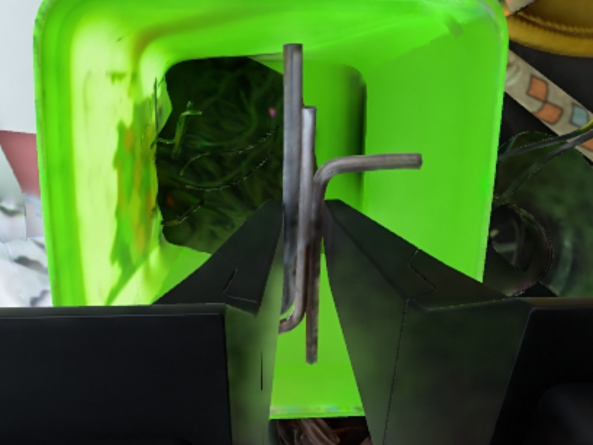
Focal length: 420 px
Q1. i need the depth for point (500, 73)
Measure in m. Just the number.
A1. 0.102

Q2. Give the depth of the thin hex key located at (308, 181) relative to the camera. Measure in m. Just the number.
A2. 0.101

Q3. Which has the larger depth value, point (351, 392) or point (561, 12)?
A3. point (561, 12)

